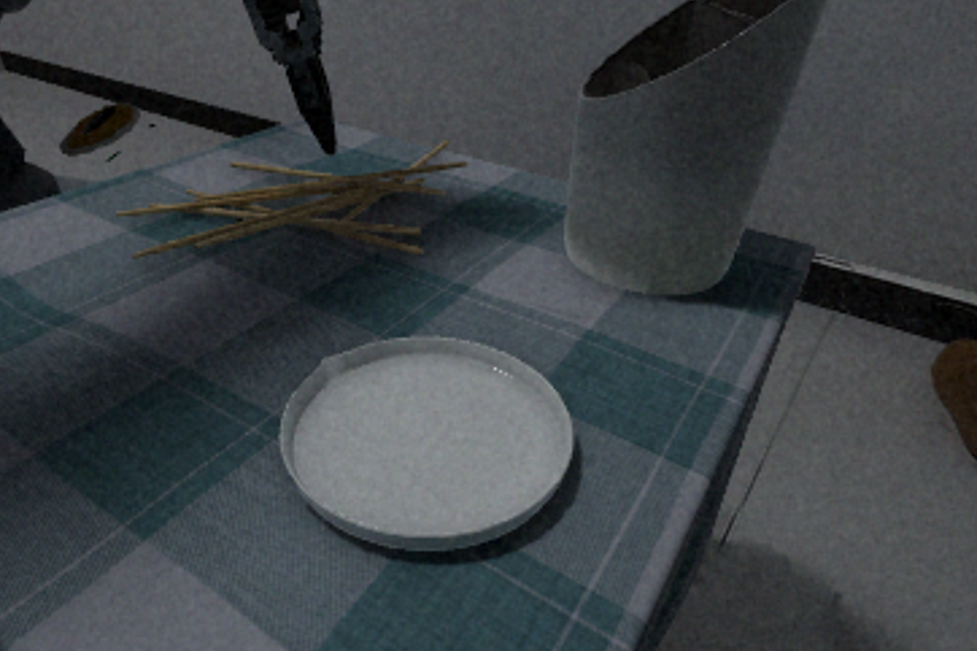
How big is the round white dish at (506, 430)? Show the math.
Real size ≈ 12.2 cm
Edges: (281, 444), (572, 444)
Size in pixels = 572 − 281 = 291 px
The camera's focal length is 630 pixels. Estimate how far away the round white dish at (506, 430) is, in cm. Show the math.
Depth = focal length × real size / size in pixels = 630 × 12.2 / 291 = 26.4 cm
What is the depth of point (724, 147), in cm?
32.1
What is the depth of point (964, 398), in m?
0.920
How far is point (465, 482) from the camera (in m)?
0.250
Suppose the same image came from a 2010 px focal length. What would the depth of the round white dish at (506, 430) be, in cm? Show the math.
Depth = focal length × real size / size in pixels = 2010 × 12.2 / 291 = 84.3 cm
